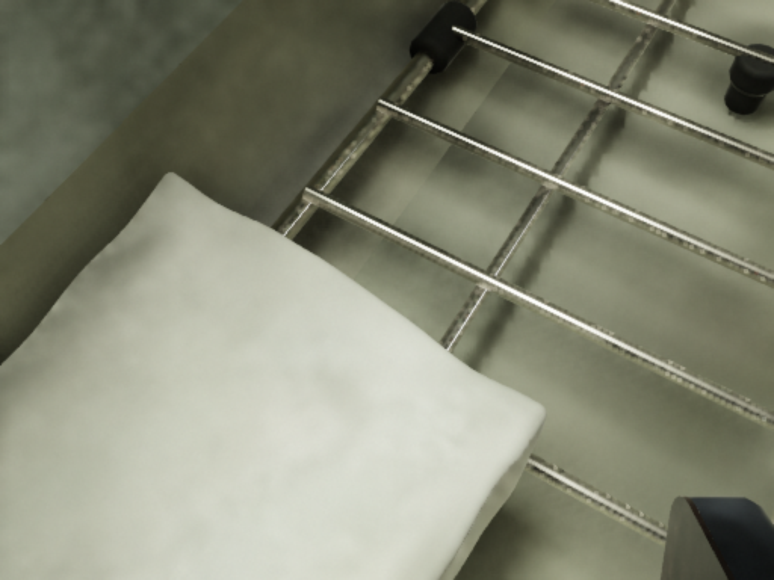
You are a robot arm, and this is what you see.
1. Report fingertip-to-pixel (416,434) range. (Unit: m) A rough figure will do.
0.04
2. How far is it from the fingertips to the sink rack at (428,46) (m)? A rough figure will do.
0.13
3. Gripper tips nearest to pixel (297,157) or pixel (86,275)?
pixel (86,275)
